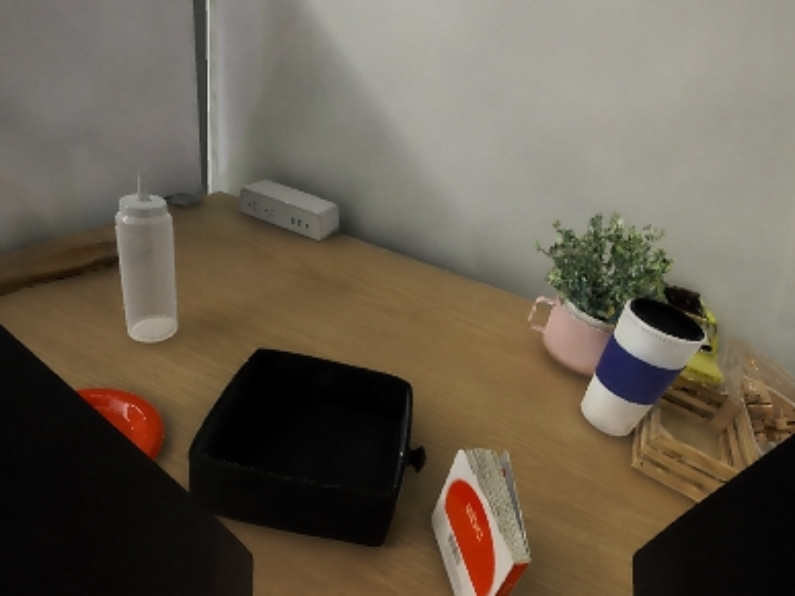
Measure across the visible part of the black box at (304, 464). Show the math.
Physical span ≈ 15.4 cm
Opposite edges: (290, 532), (328, 359)
Apparent span = √((328 - 290)² + (532 - 359)²) = 177 px
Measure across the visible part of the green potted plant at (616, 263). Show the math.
Physical span ≈ 16.3 cm
Opposite edges: (554, 286), (661, 248)
Apparent span = √((661 - 554)² + (286 - 248)²) = 114 px
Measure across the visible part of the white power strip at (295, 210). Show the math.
Physical span ≈ 19.9 cm
Opposite edges: (240, 190), (338, 226)
Apparent span = √((338 - 240)² + (226 - 190)²) = 104 px
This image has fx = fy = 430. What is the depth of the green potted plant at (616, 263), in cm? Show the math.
Distance from the camera = focal length × physical span / apparent span = 430 × 16.3 / 114 = 61.5 cm
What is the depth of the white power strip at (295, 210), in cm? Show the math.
Distance from the camera = focal length × physical span / apparent span = 430 × 19.9 / 104 = 82.3 cm
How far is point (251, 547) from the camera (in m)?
0.33
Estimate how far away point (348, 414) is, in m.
0.45
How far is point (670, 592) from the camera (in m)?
0.06
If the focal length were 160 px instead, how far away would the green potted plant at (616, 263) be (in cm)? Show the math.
Distance from the camera = focal length × physical span / apparent span = 160 × 16.3 / 114 = 22.9 cm
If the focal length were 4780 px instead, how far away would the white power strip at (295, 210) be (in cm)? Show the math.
Distance from the camera = focal length × physical span / apparent span = 4780 × 19.9 / 104 = 914.6 cm
